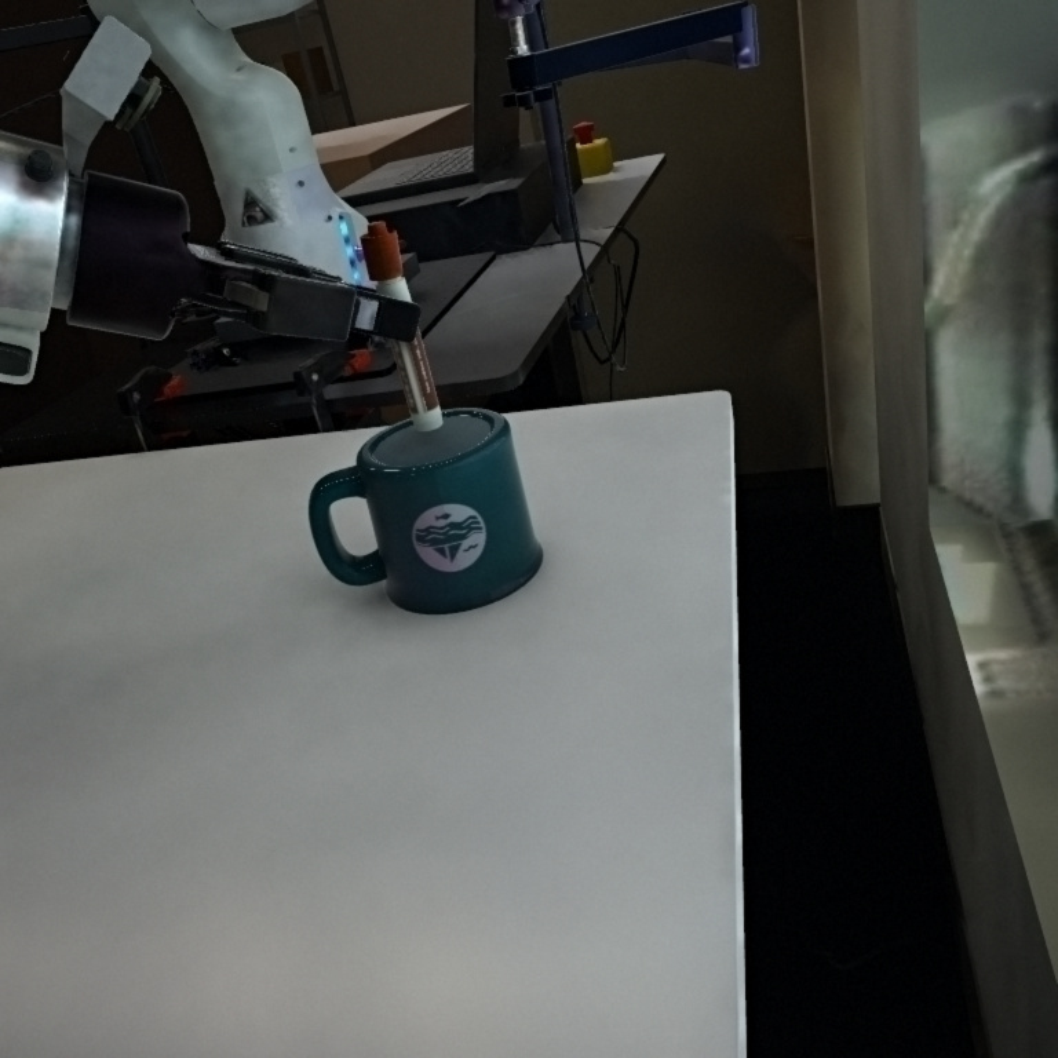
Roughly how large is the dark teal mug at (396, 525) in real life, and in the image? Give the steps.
True size ≈ 13.0 cm
Edge pixels: (315, 547), (524, 491)
Apparent size = √((524 - 315)² + (547 - 491)²) = 216 px
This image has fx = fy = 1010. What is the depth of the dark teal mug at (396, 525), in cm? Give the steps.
Depth = focal length × true size / apparent size = 1010 × 13.0 / 216 = 60.8 cm
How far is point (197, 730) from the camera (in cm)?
54.6
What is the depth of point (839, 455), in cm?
205.7
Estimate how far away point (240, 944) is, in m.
0.406
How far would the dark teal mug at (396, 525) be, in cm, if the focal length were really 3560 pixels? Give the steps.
Depth = focal length × true size / apparent size = 3560 × 13.0 / 216 = 214.3 cm
